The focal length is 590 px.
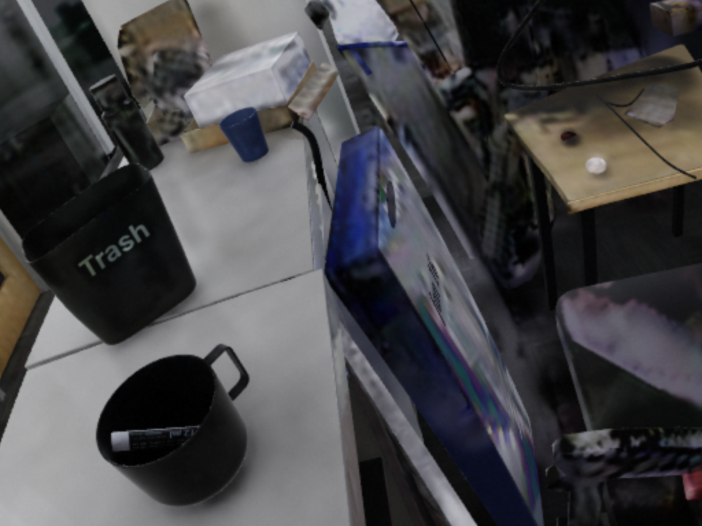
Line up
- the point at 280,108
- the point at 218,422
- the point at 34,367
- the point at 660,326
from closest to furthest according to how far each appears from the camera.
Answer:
the point at 660,326, the point at 218,422, the point at 34,367, the point at 280,108

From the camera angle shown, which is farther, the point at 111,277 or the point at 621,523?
the point at 111,277

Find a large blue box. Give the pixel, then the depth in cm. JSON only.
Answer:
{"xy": [388, 262], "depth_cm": 81.3}

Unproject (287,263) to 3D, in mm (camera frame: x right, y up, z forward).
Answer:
(-81, -1, 756)

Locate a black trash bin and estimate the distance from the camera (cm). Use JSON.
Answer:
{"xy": [102, 236], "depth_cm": 65.3}

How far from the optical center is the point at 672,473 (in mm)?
252

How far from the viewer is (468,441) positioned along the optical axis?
102.9 centimetres

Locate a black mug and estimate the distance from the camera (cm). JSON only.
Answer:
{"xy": [155, 473], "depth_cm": 44.0}

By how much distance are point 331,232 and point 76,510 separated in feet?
1.671

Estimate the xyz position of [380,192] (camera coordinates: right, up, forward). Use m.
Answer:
(0.046, 0.109, 0.913)

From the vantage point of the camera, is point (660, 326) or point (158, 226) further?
point (158, 226)

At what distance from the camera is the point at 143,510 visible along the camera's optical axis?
1.652 ft

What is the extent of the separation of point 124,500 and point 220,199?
0.571 meters

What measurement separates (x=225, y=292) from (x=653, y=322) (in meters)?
0.530

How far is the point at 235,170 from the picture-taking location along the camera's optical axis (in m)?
1.052

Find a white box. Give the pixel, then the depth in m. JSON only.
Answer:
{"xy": [255, 76], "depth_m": 1.080}

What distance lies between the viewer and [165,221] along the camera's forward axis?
2.318 feet

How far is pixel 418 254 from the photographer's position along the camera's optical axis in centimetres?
100.0

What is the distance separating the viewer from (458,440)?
101.8 centimetres

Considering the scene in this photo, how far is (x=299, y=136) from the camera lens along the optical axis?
3.542 feet

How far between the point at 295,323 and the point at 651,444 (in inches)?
18.07
